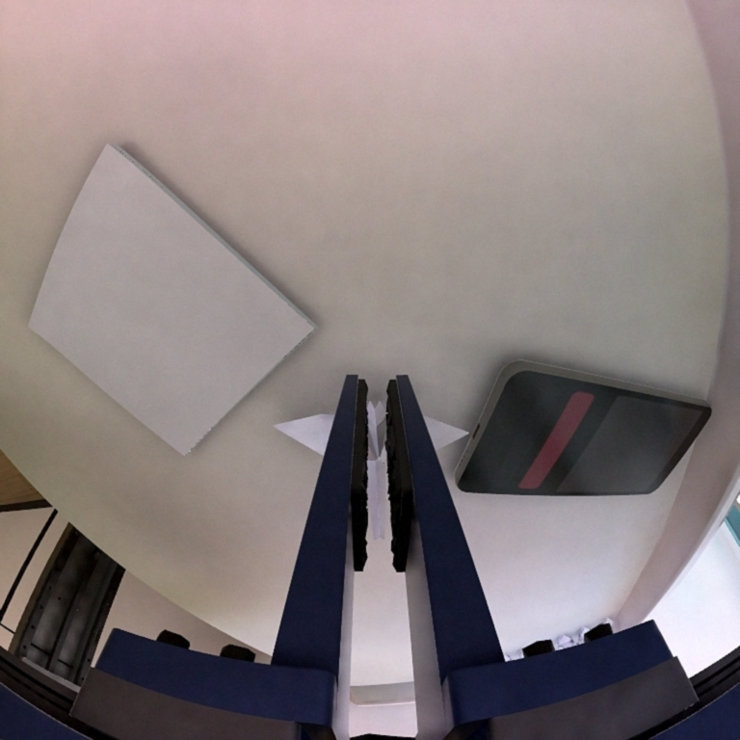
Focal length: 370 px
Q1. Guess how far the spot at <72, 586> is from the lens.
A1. 0.428 metres

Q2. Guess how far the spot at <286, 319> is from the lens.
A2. 0.129 metres

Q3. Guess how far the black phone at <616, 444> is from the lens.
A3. 0.159 metres

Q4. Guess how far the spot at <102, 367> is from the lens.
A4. 0.139 metres

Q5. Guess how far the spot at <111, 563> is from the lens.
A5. 0.535 metres

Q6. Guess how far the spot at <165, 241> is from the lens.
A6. 0.111 metres

